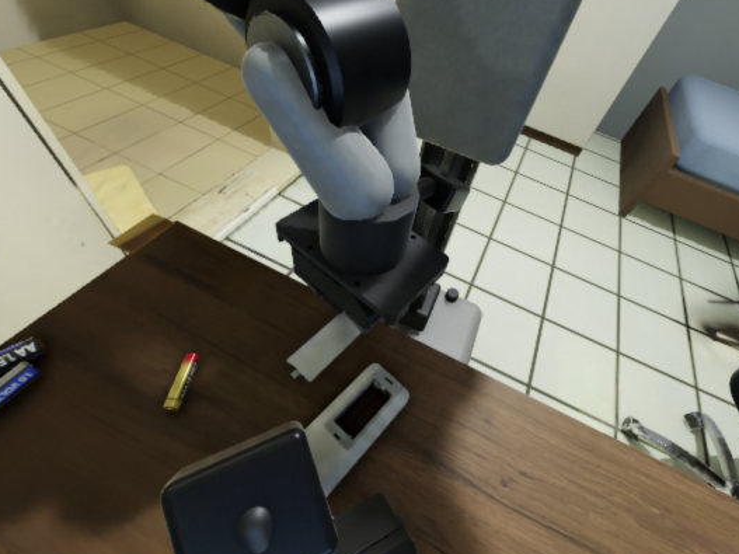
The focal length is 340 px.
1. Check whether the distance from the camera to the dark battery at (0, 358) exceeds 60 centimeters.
no
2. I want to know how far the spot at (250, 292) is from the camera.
35.2 centimeters
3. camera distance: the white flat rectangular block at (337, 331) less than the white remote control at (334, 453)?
no
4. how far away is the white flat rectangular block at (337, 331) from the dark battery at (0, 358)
24.0 centimeters
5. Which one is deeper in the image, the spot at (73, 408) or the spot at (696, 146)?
the spot at (696, 146)
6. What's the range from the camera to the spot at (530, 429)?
28.3 centimeters
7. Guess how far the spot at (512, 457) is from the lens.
26.9 centimeters
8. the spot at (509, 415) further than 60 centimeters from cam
no
